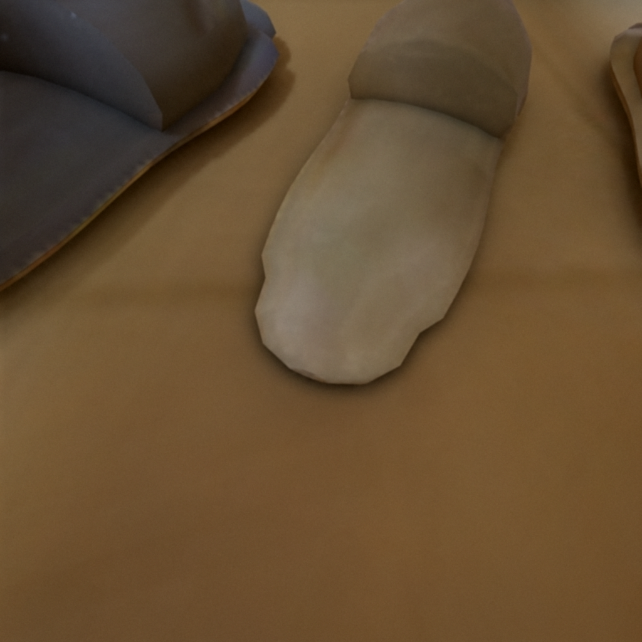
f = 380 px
[request] Please tell me the depth of the beige sandal seen at (x=336, y=295) as seen from the camera. Measure in centimeters. Reply in plain English.
[reply] By my estimate, the beige sandal seen at (x=336, y=295) is 11.1 centimetres from the camera.
[request] How far away does the spot at pixel (x=415, y=187) sit from the point where this was shot in centimeters? Reply in plain English.
[reply] The camera sees the spot at pixel (x=415, y=187) at a depth of 13.3 centimetres.
[request] distance between the spot at pixel (x=510, y=70) and the spot at pixel (x=415, y=187) in centimeters? Reply in plain English.
[reply] Measured point to point, the spot at pixel (x=510, y=70) and the spot at pixel (x=415, y=187) are 6.3 centimetres apart.
[request] What's the distance from my viewpoint to the spot at pixel (x=336, y=378) in centimeters? Reply in plain English.
[reply] The spot at pixel (x=336, y=378) lies at roughly 10.3 centimetres from the camera.
